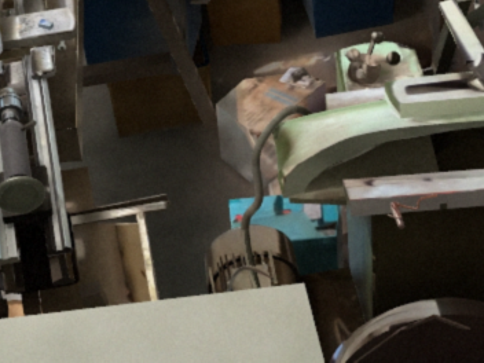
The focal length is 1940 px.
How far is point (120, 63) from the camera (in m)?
5.26
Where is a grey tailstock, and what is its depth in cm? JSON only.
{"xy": [32, 202], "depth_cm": 372.7}
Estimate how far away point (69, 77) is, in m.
4.39
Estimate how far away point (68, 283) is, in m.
3.96
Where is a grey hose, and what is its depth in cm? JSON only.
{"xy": [277, 121], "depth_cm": 404.3}
